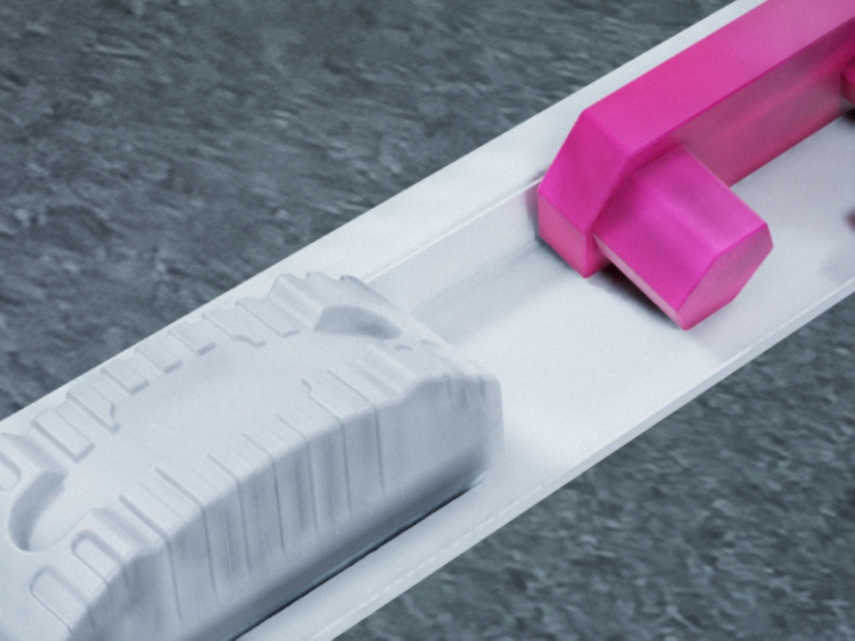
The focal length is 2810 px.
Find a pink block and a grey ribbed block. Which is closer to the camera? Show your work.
Pink block: at (666, 193), depth ≈ 73.7 cm
Grey ribbed block: at (276, 483), depth ≈ 65.1 cm
Comparison: 65.1 < 73.7
Closer to the camera: grey ribbed block
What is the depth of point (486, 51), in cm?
201.7
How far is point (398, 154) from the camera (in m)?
1.926
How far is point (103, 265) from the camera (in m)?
1.843
